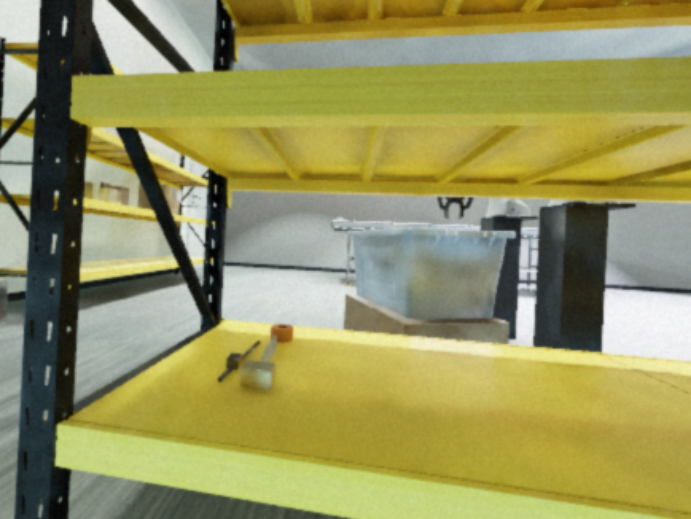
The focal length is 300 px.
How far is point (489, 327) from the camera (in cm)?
102.1
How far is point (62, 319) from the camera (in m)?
0.35
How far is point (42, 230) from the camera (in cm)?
34.9
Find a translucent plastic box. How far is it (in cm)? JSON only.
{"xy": [470, 276], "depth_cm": 103.5}
